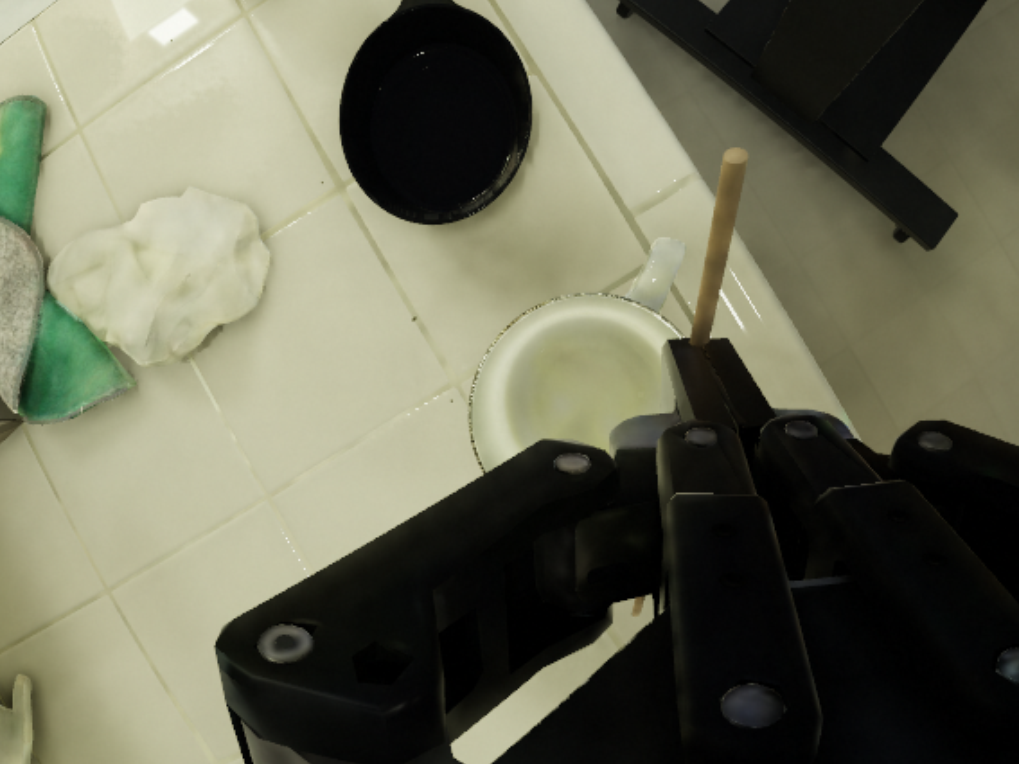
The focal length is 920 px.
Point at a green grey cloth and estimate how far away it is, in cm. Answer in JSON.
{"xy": [49, 367], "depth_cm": 43.3}
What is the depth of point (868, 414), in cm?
131.5
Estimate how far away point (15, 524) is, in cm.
43.9
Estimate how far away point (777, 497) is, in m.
0.123
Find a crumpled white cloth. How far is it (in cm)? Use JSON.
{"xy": [144, 275], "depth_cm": 43.4}
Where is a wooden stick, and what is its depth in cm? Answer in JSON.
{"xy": [721, 218], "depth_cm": 13.8}
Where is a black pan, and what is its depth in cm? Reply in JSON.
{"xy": [425, 132], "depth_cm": 43.1}
